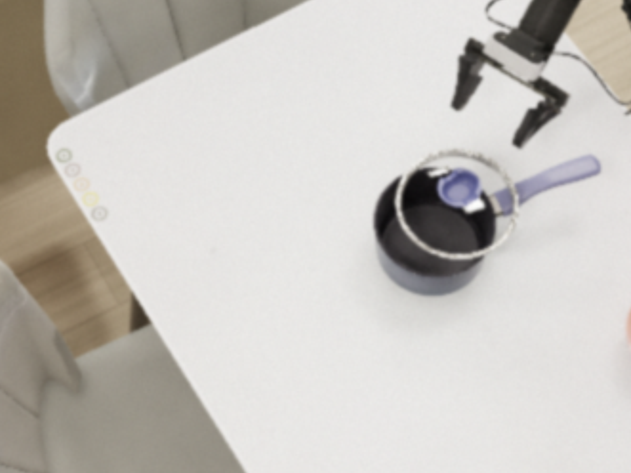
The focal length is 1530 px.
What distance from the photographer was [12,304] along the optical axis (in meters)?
2.17

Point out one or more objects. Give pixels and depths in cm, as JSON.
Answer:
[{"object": "glass lid", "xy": [464, 191], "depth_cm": 203.3}]

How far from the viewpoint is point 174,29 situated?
8.141 feet

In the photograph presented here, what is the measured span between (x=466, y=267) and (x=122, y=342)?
625 millimetres

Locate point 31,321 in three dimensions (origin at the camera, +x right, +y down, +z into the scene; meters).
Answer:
(-0.405, 0.121, 2.216)

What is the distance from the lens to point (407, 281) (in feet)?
6.80

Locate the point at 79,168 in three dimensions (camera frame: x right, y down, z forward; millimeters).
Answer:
(-336, -96, 2199)

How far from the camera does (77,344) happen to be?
2.89 meters

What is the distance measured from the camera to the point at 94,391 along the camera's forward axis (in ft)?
7.70

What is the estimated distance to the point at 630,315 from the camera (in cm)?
203.5

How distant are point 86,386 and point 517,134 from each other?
79.9 centimetres

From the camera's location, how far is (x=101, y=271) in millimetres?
2956

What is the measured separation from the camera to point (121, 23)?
94.07 inches
